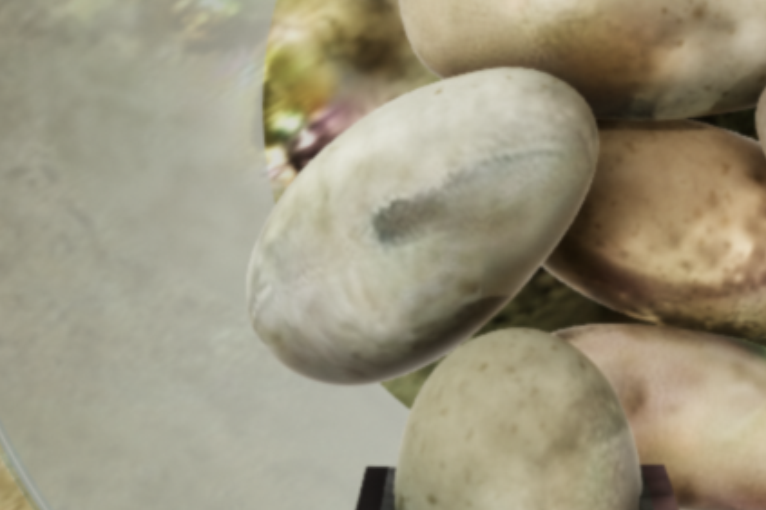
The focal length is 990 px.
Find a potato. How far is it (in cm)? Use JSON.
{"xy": [518, 454], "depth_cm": 18.3}
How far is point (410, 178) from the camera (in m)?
0.199
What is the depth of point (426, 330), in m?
0.212
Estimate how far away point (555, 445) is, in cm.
18.4
